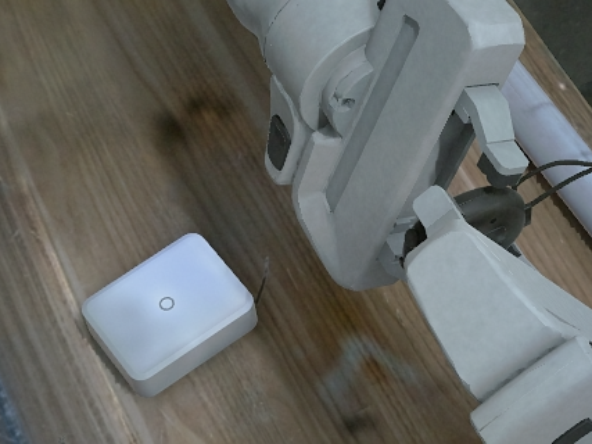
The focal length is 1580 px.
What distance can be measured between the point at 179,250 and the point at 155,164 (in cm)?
10.0

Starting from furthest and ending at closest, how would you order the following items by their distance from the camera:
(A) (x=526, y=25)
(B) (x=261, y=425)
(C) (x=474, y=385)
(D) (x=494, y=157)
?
1. (A) (x=526, y=25)
2. (B) (x=261, y=425)
3. (D) (x=494, y=157)
4. (C) (x=474, y=385)

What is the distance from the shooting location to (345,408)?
3.421 ft

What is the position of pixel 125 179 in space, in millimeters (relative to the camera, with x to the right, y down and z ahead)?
(-124, -31, 1156)

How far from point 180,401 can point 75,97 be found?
0.274 m

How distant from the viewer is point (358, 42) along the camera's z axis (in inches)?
33.77

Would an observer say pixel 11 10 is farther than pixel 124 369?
Yes

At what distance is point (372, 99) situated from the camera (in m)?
0.863

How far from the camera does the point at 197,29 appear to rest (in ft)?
4.023

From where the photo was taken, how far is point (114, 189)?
3.781ft

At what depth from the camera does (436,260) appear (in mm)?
717

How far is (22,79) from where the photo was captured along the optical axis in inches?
47.81

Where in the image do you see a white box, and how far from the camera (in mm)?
(176, 300), 1065 mm

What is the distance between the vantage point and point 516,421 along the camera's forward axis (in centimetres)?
69.2

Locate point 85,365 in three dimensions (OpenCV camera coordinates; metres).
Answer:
(-0.143, 0.098, 1.077)

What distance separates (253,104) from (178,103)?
5.7cm

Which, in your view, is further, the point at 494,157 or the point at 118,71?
the point at 118,71

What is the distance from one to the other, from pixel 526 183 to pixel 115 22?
34.9 centimetres
